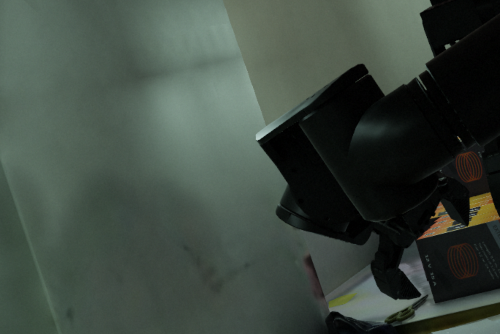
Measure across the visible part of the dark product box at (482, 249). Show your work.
True size: about 10.7 cm
Edge pixels: (475, 220), (492, 290)
Size in pixels = sqrt((492 - 475)^2 + (290 - 220)^2) = 72 px
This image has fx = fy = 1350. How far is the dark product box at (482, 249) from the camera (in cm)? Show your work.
Distance from the camera = focal length * true size / size in pixels = 1350 * 10.7 / 72 = 200.6 cm
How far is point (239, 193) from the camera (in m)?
1.873
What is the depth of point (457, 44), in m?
1.126
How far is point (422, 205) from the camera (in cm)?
151.7
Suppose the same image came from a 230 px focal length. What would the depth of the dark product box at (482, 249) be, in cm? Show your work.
Distance from the camera = focal length * true size / size in pixels = 230 * 10.7 / 72 = 34.2 cm
